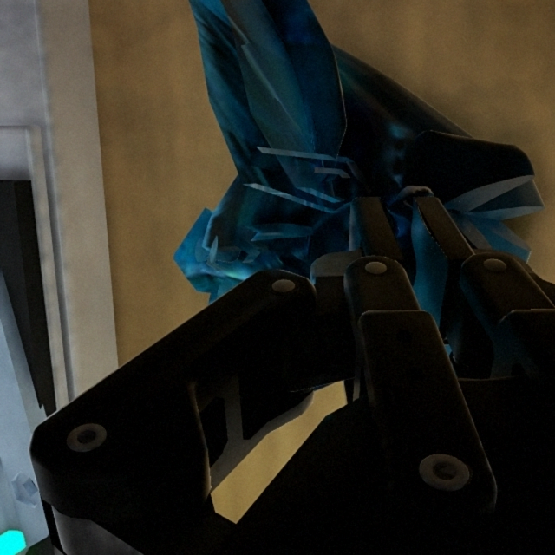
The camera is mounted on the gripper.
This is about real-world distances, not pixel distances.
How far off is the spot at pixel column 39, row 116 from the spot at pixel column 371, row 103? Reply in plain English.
A straight line from the spot at pixel column 371, row 103 to the spot at pixel column 39, row 116 would be 14.6 centimeters long.
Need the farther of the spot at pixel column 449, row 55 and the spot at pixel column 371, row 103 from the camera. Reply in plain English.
Between the spot at pixel column 449, row 55 and the spot at pixel column 371, row 103, the one lying at greater depth is the spot at pixel column 449, row 55.
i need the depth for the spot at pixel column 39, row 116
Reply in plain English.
The depth at the spot at pixel column 39, row 116 is 26.7 centimeters.
